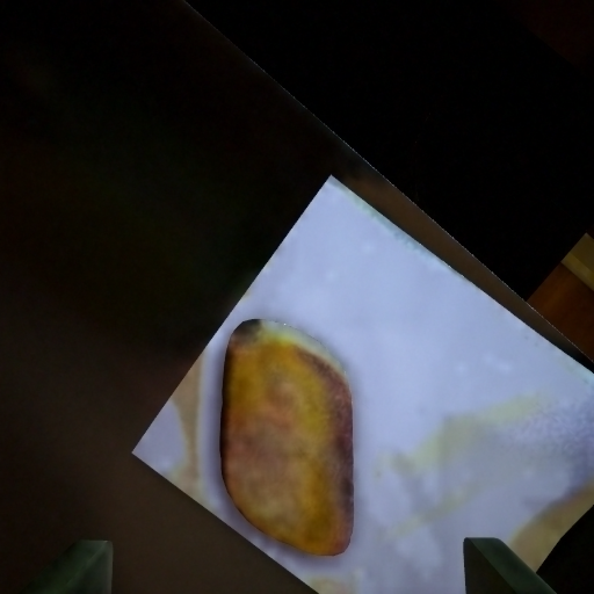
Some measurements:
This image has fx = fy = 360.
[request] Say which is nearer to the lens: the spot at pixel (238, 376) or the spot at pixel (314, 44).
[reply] The spot at pixel (238, 376)
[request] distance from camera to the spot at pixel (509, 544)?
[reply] 6.5in
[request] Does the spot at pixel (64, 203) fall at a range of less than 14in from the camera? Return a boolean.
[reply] True
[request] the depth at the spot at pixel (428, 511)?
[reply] 6.6in
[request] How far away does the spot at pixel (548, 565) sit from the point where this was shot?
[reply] 6.6in
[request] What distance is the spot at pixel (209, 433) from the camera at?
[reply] 6.8in
